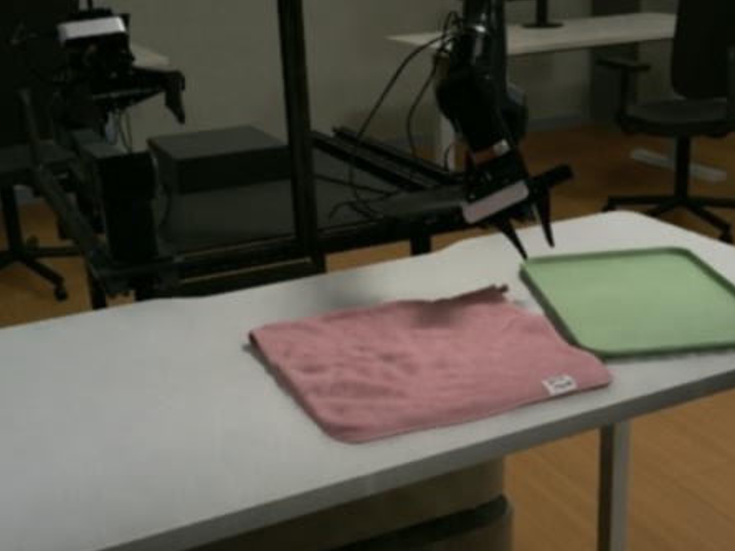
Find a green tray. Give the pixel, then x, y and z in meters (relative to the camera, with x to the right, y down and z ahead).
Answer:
(686, 304), at (0.423, 0.038, 1.387)

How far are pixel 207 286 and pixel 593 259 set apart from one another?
1.006m

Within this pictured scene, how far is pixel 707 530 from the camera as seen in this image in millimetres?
2203

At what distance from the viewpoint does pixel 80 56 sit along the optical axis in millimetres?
1459

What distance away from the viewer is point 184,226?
1.809 meters

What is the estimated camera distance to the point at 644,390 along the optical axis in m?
1.153

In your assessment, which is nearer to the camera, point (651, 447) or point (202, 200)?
point (202, 200)

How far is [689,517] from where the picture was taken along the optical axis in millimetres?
2255

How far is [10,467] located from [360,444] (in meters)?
0.352

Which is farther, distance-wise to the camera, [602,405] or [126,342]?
[126,342]

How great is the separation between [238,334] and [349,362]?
0.202 metres

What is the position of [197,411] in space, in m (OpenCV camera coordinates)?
(-0.187, 0.150, 1.163)

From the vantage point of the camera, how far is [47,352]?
1.352 metres

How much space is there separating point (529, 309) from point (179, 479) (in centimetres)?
57.5

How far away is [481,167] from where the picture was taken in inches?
53.36

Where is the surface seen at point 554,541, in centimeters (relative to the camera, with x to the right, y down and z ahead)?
(39.2, 56.1, 219.6)

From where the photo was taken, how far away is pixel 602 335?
1.300 meters

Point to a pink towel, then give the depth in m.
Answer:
[455,373], 1.194 m
